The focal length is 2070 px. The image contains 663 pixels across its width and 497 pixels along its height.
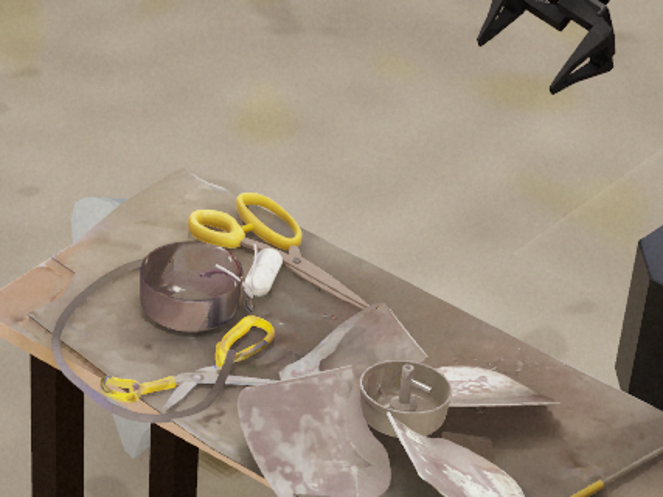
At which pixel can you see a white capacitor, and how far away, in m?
(266, 263), 2.165 m

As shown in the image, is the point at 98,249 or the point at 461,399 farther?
the point at 98,249

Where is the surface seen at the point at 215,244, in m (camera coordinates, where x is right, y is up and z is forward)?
(-0.125, 0.004, 2.227)

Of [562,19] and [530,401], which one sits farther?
[562,19]

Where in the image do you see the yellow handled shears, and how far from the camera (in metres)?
[173,381], 2.015 metres

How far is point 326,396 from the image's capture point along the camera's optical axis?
6.389 feet

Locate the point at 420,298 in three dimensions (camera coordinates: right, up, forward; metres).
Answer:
(0.093, -0.053, 2.178)

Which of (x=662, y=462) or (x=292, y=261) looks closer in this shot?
(x=662, y=462)

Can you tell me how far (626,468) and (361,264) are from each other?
410mm

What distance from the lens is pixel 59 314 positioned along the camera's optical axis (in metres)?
2.108

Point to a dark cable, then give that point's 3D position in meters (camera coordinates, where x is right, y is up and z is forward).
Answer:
(93, 286), at (-0.246, -0.039, 2.139)

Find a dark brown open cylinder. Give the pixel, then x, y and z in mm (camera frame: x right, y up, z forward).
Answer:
(197, 274), at (-141, -27, 2176)

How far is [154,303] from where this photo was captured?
208.9 cm

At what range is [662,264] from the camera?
264.5cm

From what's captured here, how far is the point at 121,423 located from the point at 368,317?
630 mm

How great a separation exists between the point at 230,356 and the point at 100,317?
0.159 meters

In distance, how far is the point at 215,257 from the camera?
2.160 meters

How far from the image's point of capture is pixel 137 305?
6.995ft

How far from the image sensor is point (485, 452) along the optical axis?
197.3 centimetres

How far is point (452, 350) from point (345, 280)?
0.156 metres

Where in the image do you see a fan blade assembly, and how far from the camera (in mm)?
(295, 420), 1931 mm

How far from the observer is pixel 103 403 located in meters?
1.980
